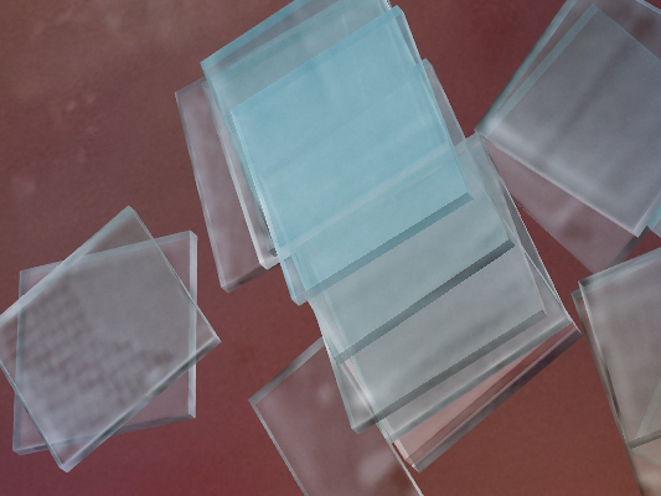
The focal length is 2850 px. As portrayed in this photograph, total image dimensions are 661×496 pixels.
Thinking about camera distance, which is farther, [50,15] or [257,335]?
[50,15]

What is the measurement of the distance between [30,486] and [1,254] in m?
0.067

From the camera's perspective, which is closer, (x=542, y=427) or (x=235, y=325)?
(x=542, y=427)

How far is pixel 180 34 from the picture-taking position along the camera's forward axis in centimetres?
74.1

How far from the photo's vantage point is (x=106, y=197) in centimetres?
73.0

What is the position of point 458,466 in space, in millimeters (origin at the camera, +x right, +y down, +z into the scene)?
(29, 50, 655)

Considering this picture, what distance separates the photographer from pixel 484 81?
0.694m

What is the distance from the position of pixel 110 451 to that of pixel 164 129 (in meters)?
0.088

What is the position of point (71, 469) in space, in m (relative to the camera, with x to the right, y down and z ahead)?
(-0.064, 0.054, 0.701)

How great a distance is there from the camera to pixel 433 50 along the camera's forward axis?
70.4cm

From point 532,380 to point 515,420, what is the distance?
0.010 meters

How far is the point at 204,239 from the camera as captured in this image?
0.711 m

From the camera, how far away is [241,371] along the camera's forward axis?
691 millimetres

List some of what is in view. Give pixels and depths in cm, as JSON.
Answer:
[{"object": "clear square", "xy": [127, 339], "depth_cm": 69.9}, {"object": "clear plate", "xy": [421, 259], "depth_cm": 65.7}]

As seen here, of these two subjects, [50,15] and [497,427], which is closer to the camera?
[497,427]

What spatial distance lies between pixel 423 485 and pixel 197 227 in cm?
9.9

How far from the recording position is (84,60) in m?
0.751

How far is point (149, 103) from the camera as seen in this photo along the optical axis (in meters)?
0.736
